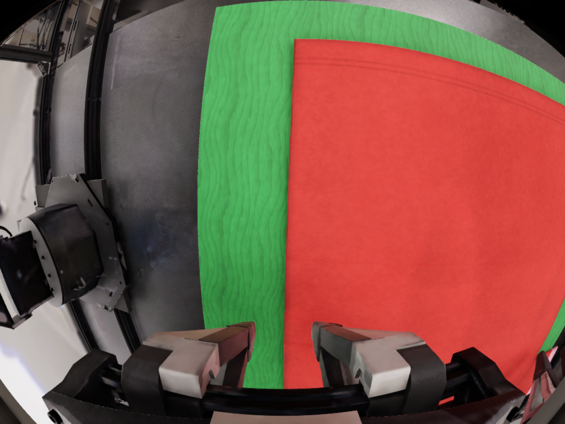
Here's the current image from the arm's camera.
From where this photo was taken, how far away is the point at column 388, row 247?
The point at column 388, row 247 sits about 143 mm away.
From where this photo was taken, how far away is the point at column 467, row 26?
The point at column 467, row 26 sits about 149 mm away.
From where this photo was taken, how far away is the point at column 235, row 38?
The point at column 235, row 38 sits about 132 mm away.
